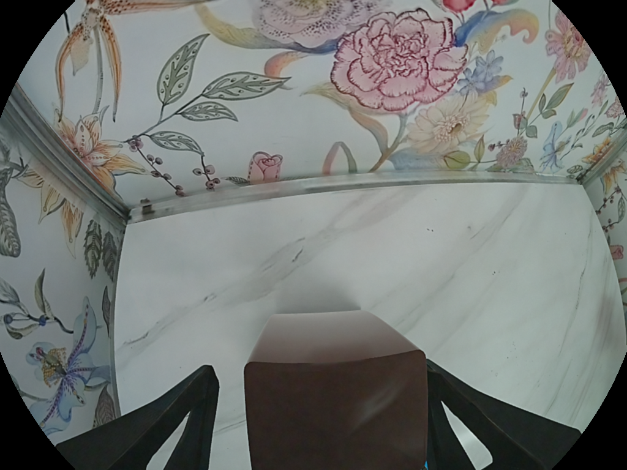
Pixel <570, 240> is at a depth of 10.1 inches.
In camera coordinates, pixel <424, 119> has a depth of 9.9 inches.
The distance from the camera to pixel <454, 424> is 6.5 inches.
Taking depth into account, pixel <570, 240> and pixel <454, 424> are 16.8 inches apart.
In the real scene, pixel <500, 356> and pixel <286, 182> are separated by 15.1 inches, point to point.
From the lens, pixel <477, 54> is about 6.2 inches away.
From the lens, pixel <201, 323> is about 8.8 inches away.
